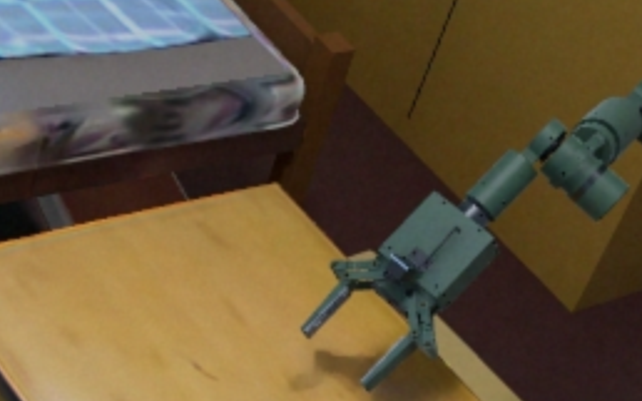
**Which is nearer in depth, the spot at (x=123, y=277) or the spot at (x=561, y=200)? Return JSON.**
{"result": "spot at (x=123, y=277)"}

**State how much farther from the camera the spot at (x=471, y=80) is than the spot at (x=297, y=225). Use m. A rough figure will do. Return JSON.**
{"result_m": 1.4}

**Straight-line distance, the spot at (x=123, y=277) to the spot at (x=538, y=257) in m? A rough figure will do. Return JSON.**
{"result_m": 1.7}

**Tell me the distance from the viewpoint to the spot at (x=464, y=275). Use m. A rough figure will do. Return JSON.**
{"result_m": 1.7}

